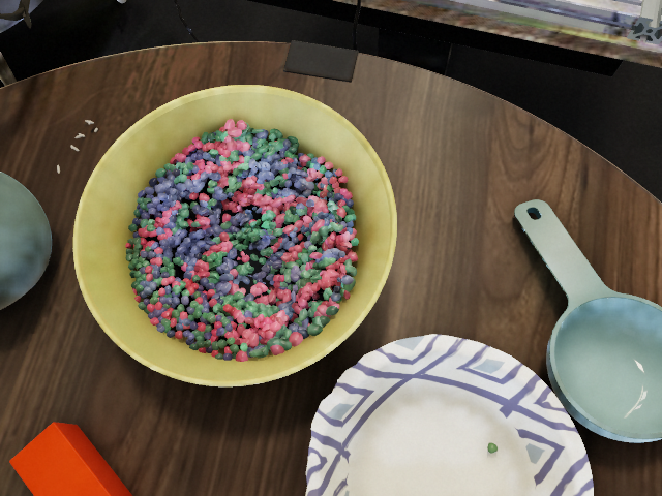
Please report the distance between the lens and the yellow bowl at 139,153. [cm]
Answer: 35.5 cm
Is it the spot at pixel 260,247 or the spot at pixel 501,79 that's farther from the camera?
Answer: the spot at pixel 501,79
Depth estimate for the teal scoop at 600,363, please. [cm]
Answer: 35.5 cm
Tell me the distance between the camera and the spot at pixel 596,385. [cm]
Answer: 34.8 cm
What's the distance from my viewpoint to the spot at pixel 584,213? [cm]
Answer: 39.1 cm
